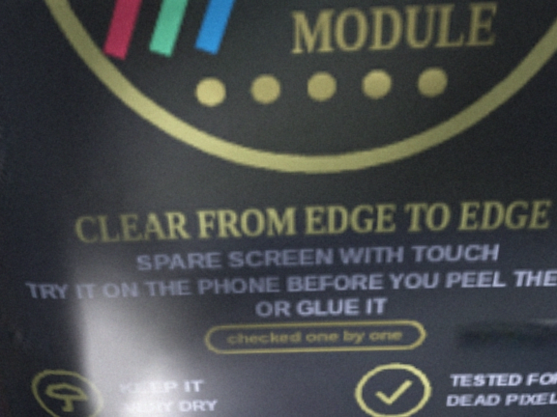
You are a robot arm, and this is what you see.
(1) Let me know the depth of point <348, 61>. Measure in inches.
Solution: approximately 2.9 inches
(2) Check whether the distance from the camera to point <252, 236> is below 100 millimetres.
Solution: yep
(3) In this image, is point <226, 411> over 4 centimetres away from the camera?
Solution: yep
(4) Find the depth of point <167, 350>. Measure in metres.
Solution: approximately 0.092 metres
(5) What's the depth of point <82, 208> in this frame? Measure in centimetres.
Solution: approximately 8.2 centimetres
